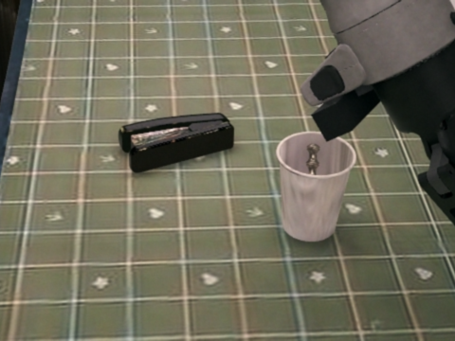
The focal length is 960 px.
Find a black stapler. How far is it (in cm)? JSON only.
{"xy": [183, 134], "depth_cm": 100.8}
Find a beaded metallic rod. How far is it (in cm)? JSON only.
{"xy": [312, 156], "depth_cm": 90.7}
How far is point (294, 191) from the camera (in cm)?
87.9
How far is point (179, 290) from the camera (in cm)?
86.0
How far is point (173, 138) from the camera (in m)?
1.000
